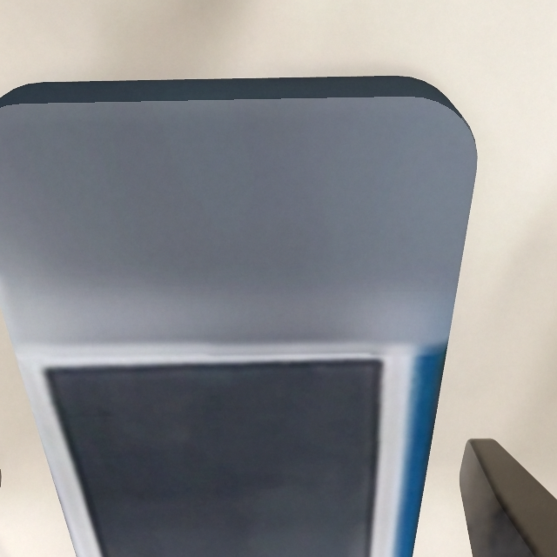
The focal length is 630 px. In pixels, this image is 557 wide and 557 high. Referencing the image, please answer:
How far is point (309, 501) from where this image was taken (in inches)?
4.19

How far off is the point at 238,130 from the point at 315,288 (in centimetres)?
2.3

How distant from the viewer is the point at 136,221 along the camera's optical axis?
0.078 m

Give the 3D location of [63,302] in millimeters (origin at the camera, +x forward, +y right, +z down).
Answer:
(84, -28, 3)

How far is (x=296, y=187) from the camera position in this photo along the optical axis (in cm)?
7.6

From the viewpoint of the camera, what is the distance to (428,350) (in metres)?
0.089

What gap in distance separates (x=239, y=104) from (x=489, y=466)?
0.062 metres

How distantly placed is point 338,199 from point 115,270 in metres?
0.030

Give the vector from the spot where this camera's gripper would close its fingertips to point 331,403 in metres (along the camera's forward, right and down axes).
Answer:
(-0.009, 0.016, -0.011)

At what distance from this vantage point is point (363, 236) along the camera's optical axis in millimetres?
79

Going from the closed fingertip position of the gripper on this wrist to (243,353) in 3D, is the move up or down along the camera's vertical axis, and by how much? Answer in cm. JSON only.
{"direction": "up", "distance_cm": 1.9}

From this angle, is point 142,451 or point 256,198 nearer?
point 256,198

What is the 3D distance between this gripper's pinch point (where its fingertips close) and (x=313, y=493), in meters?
0.015

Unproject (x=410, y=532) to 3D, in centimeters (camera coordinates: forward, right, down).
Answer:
(11.1, 2.3, 4.5)

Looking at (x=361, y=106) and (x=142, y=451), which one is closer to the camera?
(x=361, y=106)

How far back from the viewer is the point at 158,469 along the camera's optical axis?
0.101 metres

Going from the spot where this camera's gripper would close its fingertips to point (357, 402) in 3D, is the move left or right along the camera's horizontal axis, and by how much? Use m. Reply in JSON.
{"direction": "right", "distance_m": 0.020}

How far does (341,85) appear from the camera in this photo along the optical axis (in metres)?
0.074

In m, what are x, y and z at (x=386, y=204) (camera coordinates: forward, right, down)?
(0.077, 0.013, -0.009)

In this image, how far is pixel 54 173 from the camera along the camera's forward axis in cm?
7.4

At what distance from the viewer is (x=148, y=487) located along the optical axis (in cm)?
10.4

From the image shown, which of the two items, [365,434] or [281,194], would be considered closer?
[281,194]

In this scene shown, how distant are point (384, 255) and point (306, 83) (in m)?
0.023

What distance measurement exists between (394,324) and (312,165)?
0.085 feet

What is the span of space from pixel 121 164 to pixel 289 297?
2.7 centimetres
